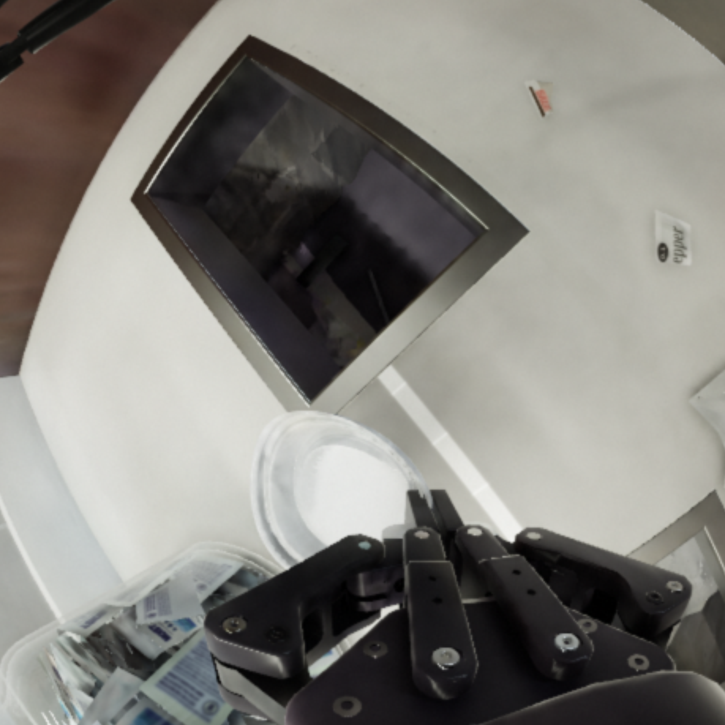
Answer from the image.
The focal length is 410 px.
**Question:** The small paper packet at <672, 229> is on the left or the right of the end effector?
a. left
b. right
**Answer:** b

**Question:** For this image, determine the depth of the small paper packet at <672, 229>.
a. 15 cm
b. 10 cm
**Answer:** a

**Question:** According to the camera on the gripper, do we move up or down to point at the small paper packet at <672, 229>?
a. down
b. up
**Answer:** b

